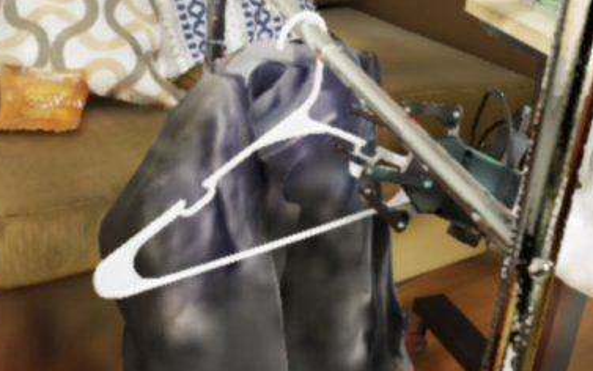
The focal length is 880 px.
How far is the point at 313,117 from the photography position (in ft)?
3.410

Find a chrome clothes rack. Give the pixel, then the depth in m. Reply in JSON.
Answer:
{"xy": [589, 5], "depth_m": 0.397}

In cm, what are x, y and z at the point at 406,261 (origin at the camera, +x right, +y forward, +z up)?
(24.2, 194.9, -16.8)

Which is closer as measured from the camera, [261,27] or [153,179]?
[153,179]

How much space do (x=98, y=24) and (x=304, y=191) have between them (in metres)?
0.645

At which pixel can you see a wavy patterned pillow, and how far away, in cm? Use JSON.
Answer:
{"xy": [57, 18], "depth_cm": 152.2}

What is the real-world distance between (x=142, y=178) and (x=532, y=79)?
4.308 feet

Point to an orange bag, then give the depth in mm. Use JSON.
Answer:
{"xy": [47, 102], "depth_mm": 1479}

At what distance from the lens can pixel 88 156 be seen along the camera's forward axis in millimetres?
1392

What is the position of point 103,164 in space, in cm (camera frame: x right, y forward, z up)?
(-30.5, 138.4, 3.3)

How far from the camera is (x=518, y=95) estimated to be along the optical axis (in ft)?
6.311

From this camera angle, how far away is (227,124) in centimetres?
92.6

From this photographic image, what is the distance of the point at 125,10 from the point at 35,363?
639 mm

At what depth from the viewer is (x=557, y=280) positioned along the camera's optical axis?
1.388 m

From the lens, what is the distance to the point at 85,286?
1.420 m

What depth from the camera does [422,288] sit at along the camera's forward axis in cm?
204.2

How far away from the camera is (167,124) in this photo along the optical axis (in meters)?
0.958

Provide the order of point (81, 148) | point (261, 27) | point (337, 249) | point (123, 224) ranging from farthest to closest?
point (261, 27) → point (81, 148) → point (337, 249) → point (123, 224)

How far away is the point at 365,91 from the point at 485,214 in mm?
183

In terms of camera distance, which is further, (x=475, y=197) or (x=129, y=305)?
(x=129, y=305)

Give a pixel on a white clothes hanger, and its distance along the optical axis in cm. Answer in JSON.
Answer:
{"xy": [118, 275], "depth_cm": 76.4}
